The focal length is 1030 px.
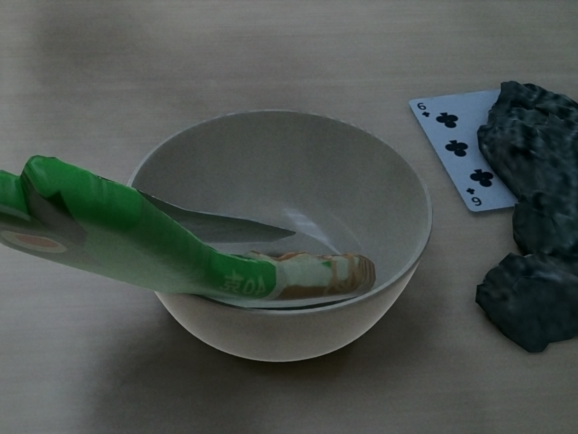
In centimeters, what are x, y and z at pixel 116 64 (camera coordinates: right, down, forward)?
(-9.1, -8.0, 53.9)

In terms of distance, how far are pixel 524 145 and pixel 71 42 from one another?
0.812 feet

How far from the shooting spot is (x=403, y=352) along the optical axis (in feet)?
1.311

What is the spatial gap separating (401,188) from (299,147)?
0.051 meters

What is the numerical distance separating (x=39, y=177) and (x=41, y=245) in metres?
0.043

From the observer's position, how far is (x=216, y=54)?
55.0 cm

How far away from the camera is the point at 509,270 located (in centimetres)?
41.9

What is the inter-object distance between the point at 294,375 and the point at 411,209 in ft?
0.257

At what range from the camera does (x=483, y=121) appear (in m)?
0.510

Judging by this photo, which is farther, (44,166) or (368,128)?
(368,128)

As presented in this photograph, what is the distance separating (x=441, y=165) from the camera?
19.15 inches

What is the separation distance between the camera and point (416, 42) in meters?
0.566

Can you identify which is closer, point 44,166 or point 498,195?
point 44,166

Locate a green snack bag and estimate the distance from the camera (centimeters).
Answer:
(109, 216), 27.1 centimeters

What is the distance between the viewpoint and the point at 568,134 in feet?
1.559

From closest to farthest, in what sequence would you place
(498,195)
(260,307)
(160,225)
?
(160,225)
(260,307)
(498,195)

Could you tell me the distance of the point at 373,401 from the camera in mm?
381

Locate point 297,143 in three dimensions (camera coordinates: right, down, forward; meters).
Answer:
(0.004, -0.031, 0.431)
